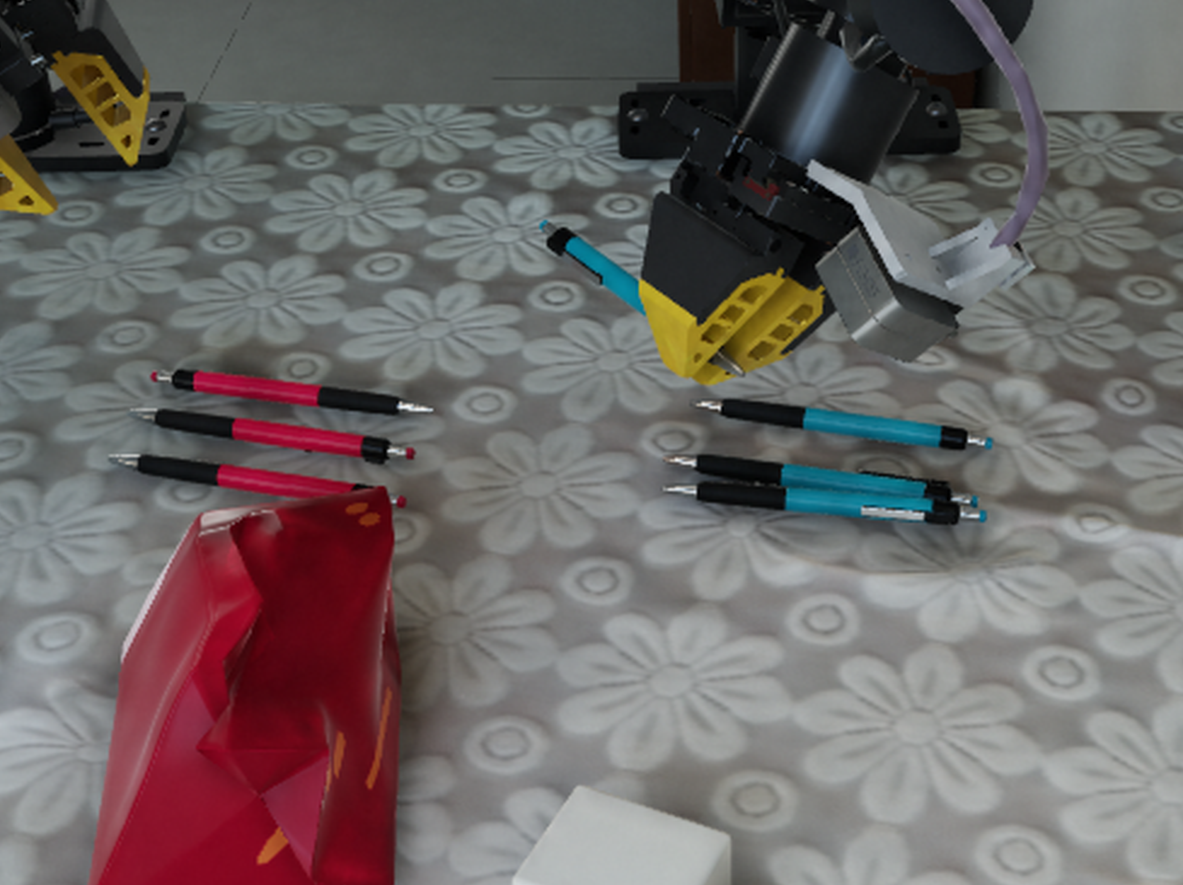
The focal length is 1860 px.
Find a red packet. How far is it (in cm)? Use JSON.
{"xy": [223, 654], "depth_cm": 62.6}
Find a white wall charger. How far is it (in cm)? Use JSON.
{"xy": [647, 883], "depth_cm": 61.4}
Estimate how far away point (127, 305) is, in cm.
95.8
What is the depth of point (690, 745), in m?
0.70
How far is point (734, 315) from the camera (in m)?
0.74
